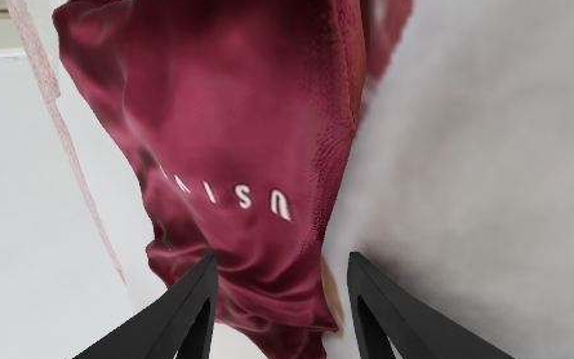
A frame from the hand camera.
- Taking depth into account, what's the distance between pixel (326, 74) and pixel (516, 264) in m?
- 0.066 m.
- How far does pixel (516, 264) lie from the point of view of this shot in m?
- 0.077 m.
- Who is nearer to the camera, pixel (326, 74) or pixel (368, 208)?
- Pixel (326, 74).
